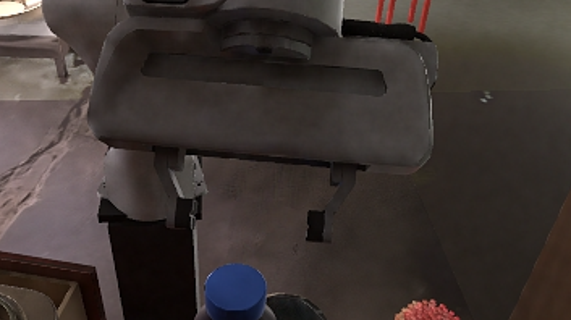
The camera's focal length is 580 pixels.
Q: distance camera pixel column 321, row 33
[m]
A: The camera is 0.344 m from pixel column 321, row 33.
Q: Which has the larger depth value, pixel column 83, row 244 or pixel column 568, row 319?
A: It would be pixel column 83, row 244.
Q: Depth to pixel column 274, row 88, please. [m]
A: It's roughly 0.338 m from the lens.
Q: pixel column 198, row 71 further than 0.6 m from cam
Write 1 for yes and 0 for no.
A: 0
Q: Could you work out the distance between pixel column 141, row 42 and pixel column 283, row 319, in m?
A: Roughly 1.382 m in a straight line.
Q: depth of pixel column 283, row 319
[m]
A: Close to 1.621 m.
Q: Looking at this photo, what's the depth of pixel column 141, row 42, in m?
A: 0.339 m or so.
